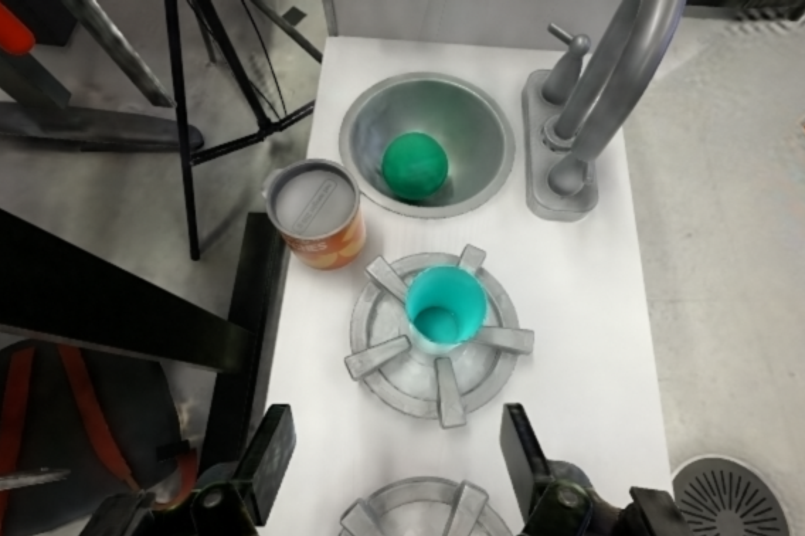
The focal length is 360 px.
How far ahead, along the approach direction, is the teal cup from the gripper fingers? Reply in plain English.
Estimated 11.0 cm.
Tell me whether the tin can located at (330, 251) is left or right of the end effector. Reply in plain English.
Left for the tin can located at (330, 251).
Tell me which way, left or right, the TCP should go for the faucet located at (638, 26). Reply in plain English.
The answer is right.
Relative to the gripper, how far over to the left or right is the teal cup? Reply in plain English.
It's 4.1 cm to the right.
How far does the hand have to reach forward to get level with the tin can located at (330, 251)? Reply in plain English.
About 13.1 cm along the axis.
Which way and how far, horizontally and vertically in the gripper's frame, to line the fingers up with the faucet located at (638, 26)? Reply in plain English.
It's 11.8 cm to the right and 15.5 cm up in the gripper's frame.
